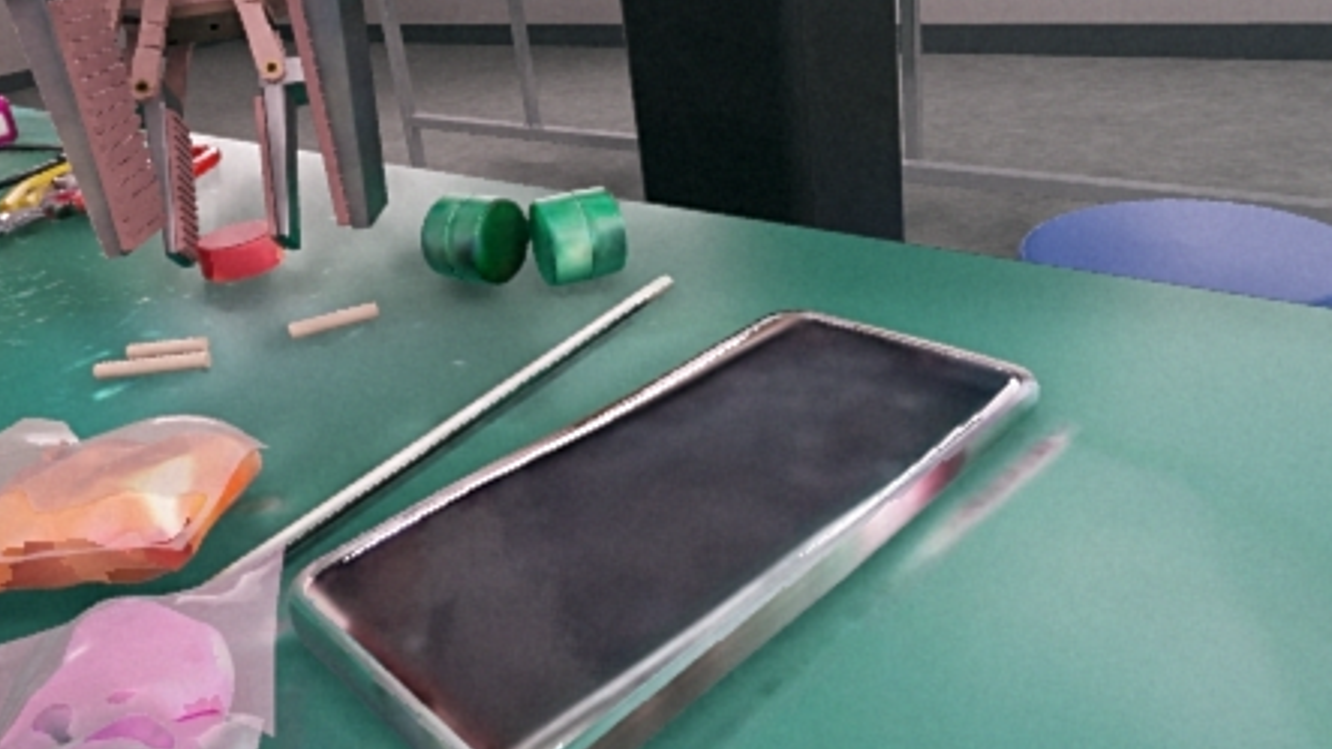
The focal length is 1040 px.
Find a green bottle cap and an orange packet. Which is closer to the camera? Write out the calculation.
Green bottle cap: pixel (461, 245), depth ≈ 36.5 cm
Orange packet: pixel (97, 503), depth ≈ 22.3 cm
Depths: 22.3 < 36.5
Closer to the camera: orange packet
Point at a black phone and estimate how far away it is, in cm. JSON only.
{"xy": [476, 624], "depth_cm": 19.1}
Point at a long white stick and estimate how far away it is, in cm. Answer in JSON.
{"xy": [341, 500], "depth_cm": 24.9}
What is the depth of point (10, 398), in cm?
34.4
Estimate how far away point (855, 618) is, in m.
0.195
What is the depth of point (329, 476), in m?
0.269
